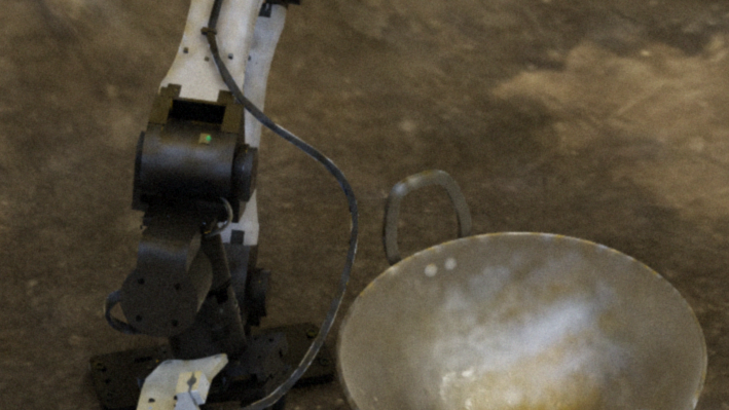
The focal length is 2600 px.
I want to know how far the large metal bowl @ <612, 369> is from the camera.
It's 7.0 ft away.
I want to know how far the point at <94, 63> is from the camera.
It's 8.4 ft away.
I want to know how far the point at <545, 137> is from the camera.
It's 8.2 ft away.
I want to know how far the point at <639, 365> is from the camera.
It's 7.0 ft away.
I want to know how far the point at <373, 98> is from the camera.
It's 8.3 ft away.
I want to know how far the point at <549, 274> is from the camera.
It's 7.1 ft away.
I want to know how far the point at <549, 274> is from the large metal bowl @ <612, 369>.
Approximately 0.3 ft.
